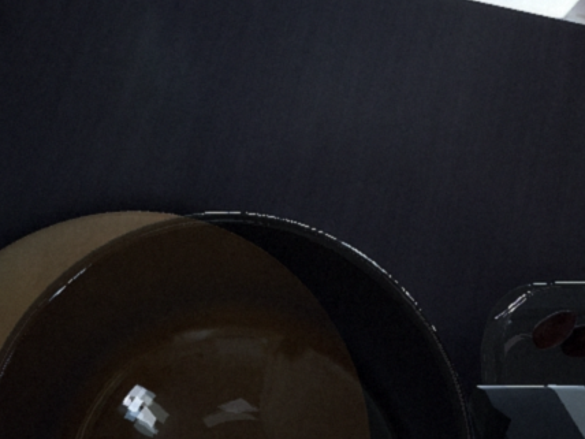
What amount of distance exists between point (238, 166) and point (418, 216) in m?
0.080

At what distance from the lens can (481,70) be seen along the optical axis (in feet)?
0.914

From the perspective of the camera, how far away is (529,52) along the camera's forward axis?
0.284m

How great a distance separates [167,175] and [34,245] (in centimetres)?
6.2

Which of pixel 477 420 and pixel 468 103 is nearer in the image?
pixel 477 420

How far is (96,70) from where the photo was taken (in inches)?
10.29

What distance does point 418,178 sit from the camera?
0.260 metres

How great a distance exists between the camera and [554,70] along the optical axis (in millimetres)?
282

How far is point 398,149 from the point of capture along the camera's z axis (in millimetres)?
263

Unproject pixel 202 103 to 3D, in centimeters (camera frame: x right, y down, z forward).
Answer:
(-4.0, -5.2, 26.1)

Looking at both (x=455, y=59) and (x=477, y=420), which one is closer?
(x=477, y=420)

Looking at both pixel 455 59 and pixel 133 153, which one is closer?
pixel 133 153

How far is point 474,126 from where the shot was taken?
0.270 metres

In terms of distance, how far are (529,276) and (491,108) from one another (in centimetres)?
7.8

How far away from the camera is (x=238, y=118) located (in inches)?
10.26

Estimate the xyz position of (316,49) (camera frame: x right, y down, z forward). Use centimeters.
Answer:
(1.1, -7.8, 27.4)

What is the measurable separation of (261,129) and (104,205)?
76 mm
